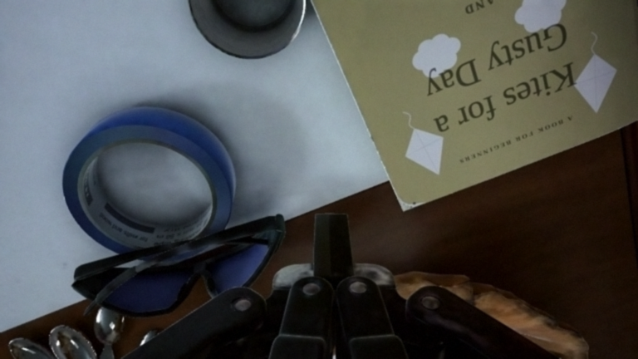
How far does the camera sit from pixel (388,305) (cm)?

approximately 13.4 centimeters

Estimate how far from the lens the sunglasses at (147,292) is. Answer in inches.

approximately 12.8 inches

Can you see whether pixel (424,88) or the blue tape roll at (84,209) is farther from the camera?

the blue tape roll at (84,209)

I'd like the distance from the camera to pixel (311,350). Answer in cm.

approximately 10.7 centimeters

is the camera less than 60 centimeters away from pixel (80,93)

yes

